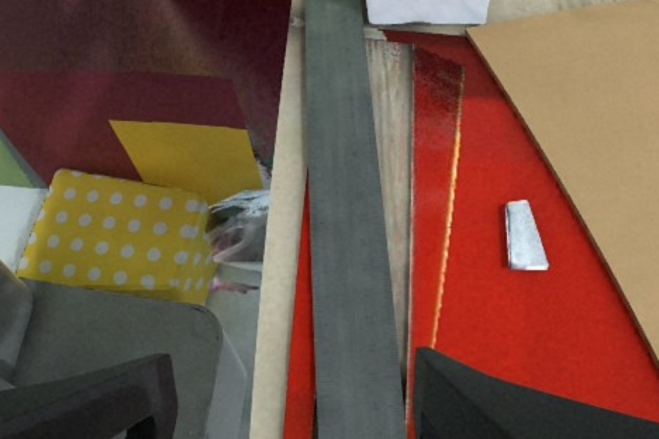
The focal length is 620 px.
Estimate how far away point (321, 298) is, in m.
0.210
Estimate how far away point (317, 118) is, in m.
0.253
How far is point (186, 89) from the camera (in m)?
0.756
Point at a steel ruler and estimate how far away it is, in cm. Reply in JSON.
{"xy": [351, 396], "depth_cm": 19.0}
